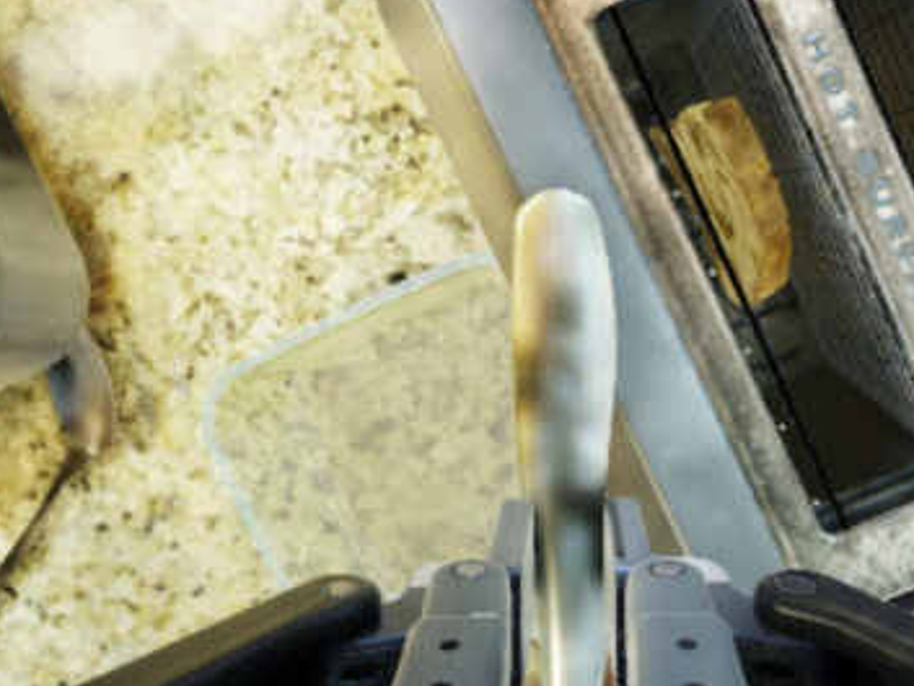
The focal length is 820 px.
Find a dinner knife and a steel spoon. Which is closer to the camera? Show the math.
Dinner knife: at (573, 384), depth ≈ 16.0 cm
Steel spoon: at (84, 402), depth ≈ 41.5 cm
Comparison: 16.0 < 41.5
Closer: dinner knife
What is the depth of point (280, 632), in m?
0.106
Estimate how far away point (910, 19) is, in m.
0.265
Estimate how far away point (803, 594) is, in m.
0.115
